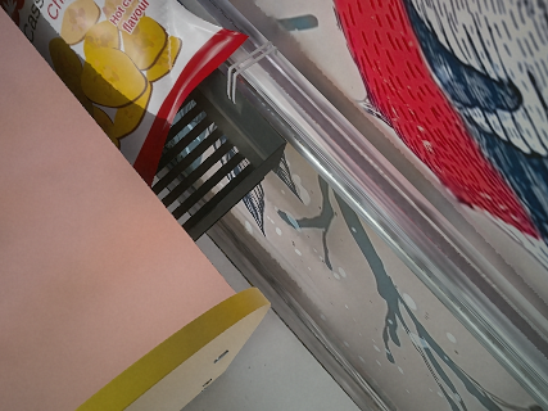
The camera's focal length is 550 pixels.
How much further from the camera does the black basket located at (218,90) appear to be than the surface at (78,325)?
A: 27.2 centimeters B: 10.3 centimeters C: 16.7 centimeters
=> B
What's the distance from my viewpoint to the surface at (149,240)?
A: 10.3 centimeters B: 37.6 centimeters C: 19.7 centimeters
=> B
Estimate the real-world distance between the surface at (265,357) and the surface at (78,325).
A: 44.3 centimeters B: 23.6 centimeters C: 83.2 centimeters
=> A
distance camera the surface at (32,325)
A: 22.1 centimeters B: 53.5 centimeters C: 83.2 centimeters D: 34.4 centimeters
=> D
